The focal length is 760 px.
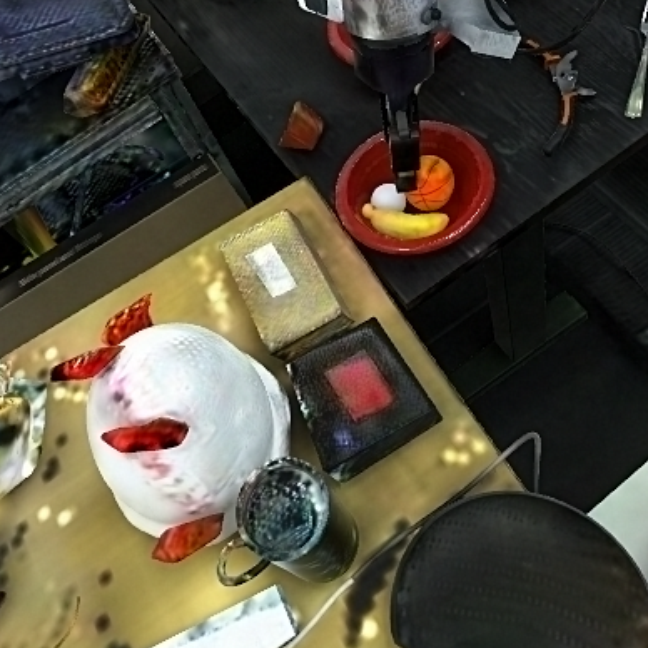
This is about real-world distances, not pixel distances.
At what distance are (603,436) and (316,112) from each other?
842 mm

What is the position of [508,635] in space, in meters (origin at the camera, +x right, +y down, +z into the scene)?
(0.142, 0.240, 0.596)

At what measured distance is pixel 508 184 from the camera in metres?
0.86

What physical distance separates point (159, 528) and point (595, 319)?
1.10m

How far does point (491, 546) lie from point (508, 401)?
0.90m

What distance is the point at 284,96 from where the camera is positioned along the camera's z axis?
101.5 cm

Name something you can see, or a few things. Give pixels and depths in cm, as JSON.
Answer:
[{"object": "block", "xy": [308, 121], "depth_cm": 94.8}, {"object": "pliers", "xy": [556, 64], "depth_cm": 91.3}, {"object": "dark mug", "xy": [271, 510], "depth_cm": 61.8}, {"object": "black box", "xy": [343, 396], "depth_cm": 71.5}]

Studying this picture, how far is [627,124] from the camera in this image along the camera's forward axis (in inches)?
33.71

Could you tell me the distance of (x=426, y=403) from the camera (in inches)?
27.55

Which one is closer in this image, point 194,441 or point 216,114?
point 194,441

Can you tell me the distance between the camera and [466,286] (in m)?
1.63

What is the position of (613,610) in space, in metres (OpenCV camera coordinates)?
(0.219, 0.216, 0.583)

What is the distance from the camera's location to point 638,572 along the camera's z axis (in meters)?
0.60

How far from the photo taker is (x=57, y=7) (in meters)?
1.00

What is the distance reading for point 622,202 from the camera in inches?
63.96

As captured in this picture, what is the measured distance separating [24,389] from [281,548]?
42.4 centimetres

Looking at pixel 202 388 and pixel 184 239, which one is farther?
pixel 184 239
